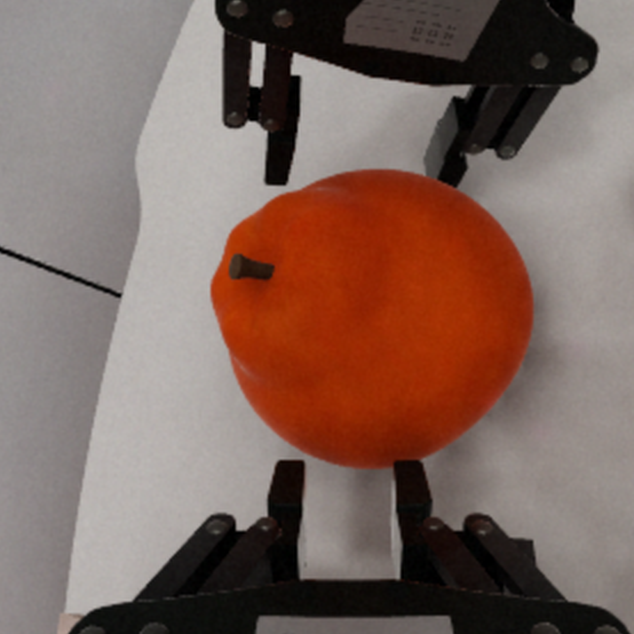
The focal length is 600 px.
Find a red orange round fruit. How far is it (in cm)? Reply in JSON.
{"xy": [337, 268], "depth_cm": 12.5}
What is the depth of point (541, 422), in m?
0.178
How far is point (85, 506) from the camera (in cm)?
25.8
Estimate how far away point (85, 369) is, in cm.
28.6
